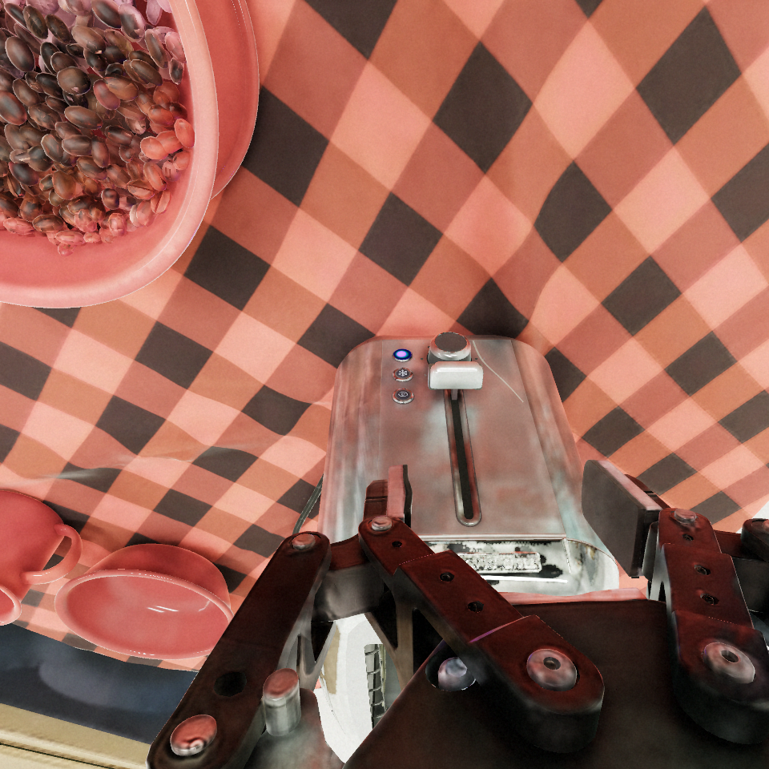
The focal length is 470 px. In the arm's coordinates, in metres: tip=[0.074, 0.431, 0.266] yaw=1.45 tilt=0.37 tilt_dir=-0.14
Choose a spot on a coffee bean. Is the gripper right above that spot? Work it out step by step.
Coffee bean: pixel (24, 52)
Going straight down, the gripper lands at: (450, 284)
Gap right in the picture ≈ -0.159 m
Gap up in the picture ≈ 0.122 m
Picture right, in the arm's axes = (cos(yaw), sin(yaw)) = (cos(1.45), sin(1.45)) = (0.121, 0.993)
Picture up, in the arm's axes = (-sin(yaw), cos(yaw)) = (-0.993, 0.121)
Move = gap right × picture right + gap up × picture up = -0.159 × (0.121, 0.993) + 0.122 × (-0.993, 0.121) = (-0.140, -0.143) m
Goal = tip + move = (0.074, 0.431) + (-0.140, -0.143) = (-0.066, 0.288) m
Distance to move = √((-0.140)² + (-0.143)²) = 0.200 m
Lined up (within 0.02 m)? 0.200 ≥ 0.02, so no
